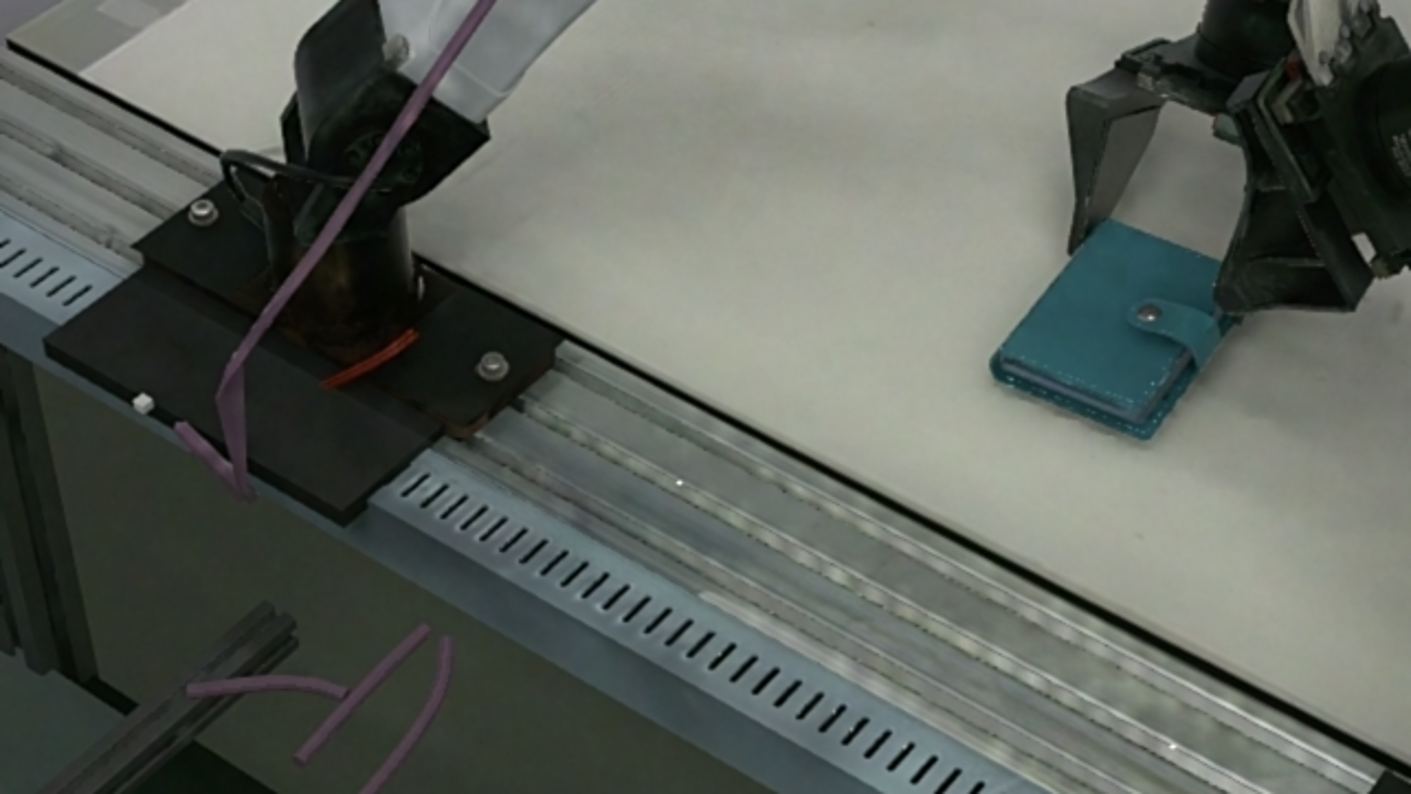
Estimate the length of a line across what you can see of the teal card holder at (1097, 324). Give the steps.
Real size ≈ 7.8 cm
Edge pixels: (1053, 280), (1191, 382)
Size in pixels = √((1191 - 1053)² + (382 - 280)²) = 172 px
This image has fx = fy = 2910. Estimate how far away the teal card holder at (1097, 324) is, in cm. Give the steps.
Depth = focal length · real size / size in pixels = 2910 · 7.8 / 172 = 132.0 cm
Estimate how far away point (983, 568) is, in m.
1.220
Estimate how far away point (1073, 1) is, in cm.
152.2
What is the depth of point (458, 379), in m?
1.282
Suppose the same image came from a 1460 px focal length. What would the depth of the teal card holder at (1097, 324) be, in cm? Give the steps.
Depth = focal length · real size / size in pixels = 1460 · 7.8 / 172 = 66.2 cm
